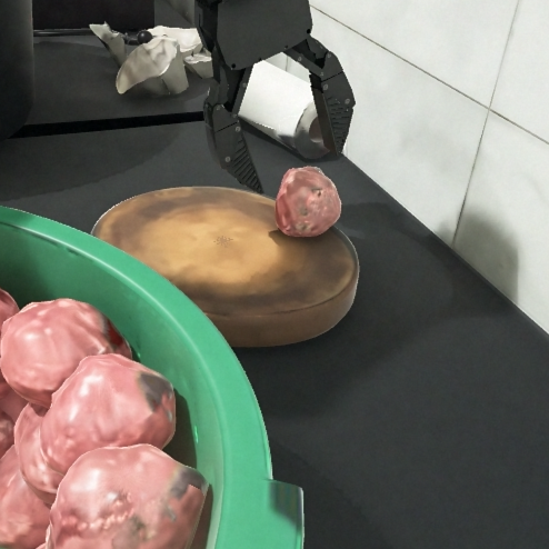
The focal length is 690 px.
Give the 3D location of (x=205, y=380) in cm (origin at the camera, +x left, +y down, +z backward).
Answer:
(3.4, 5.2, -33.2)

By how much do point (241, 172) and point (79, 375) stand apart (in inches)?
12.74

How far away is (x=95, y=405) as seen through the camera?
32.3 cm

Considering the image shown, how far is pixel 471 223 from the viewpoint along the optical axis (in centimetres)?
71.8

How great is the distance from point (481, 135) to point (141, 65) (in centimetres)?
56.3

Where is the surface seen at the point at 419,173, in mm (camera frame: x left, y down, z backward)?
(-167, -115, -791)

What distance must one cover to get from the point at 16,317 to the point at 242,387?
143 mm

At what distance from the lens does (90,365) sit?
13.23 inches

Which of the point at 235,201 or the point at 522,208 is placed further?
the point at 235,201

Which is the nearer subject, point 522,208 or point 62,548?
point 62,548

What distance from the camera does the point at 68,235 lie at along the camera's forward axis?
1.371 feet

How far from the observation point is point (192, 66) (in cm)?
114.0

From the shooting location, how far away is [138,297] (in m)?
0.385

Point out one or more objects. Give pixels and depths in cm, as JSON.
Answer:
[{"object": "crumpled cloth", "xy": [155, 78], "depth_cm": 104.5}, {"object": "meatball", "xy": [136, 536], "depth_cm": 27.3}]

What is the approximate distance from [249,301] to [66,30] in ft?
2.886

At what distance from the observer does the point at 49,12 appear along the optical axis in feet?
4.188

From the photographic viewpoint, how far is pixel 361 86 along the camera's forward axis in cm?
88.0

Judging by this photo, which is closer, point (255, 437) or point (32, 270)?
point (255, 437)
